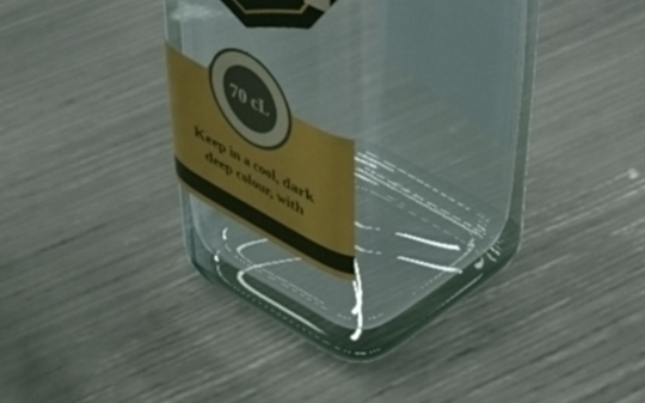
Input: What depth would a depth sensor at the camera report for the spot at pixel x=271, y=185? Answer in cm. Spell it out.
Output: fifty-eight centimetres
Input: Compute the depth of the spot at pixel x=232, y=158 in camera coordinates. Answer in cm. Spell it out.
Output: fifty-eight centimetres
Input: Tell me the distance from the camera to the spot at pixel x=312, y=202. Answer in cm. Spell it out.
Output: fifty-seven centimetres
